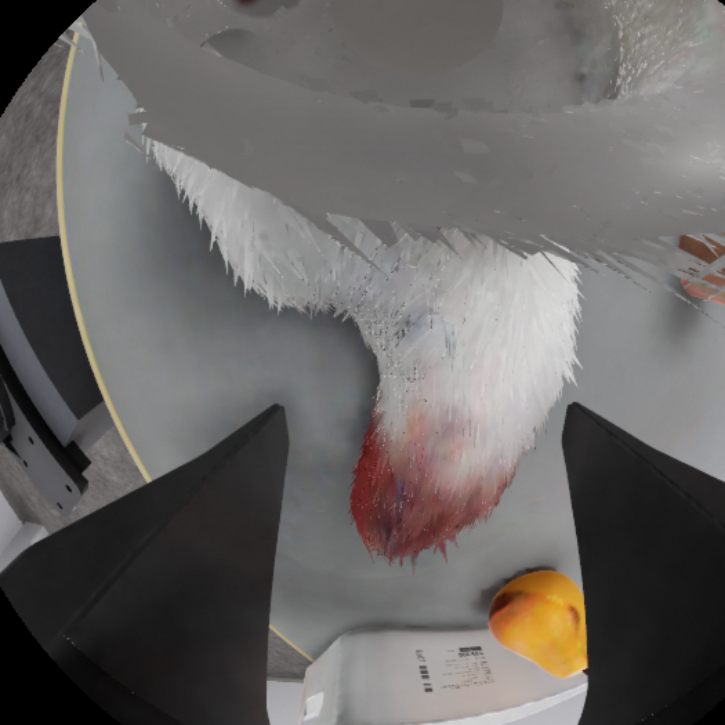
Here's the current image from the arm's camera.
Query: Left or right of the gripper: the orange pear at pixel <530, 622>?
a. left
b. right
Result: b
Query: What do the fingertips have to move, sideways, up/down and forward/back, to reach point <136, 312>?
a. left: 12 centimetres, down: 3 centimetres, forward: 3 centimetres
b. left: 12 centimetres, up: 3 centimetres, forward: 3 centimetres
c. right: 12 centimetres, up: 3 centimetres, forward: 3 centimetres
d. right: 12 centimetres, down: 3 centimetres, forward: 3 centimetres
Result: b
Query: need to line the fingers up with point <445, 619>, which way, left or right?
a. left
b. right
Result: b
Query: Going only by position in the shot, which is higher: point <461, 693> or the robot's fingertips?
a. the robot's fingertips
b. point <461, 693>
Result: a
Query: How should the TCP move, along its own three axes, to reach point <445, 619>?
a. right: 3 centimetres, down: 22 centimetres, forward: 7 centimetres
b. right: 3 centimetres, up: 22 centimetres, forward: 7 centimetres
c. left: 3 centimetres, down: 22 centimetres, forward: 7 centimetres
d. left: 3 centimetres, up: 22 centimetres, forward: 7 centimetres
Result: a
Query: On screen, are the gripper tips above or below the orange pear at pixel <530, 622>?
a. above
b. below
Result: a
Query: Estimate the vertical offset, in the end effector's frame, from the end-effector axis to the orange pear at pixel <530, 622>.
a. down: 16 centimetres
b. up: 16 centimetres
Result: a
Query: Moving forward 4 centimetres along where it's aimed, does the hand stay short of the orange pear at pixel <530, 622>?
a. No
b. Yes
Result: a
